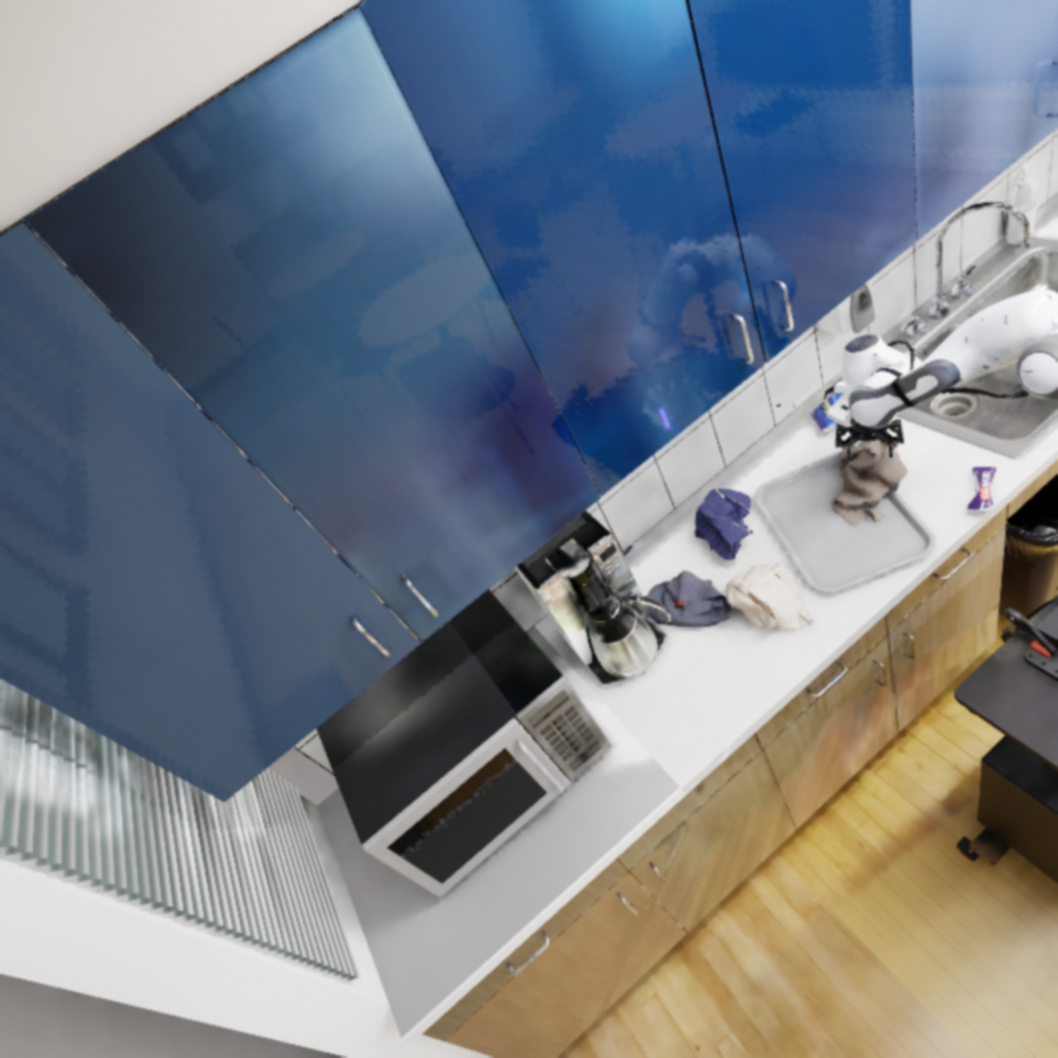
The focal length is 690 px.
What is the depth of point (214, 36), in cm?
74.2
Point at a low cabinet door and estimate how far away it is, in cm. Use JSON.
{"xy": [692, 856], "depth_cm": 173.4}
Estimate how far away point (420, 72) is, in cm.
84.1
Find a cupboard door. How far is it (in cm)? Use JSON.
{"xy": [806, 90], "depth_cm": 113.1}
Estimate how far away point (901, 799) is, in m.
2.049
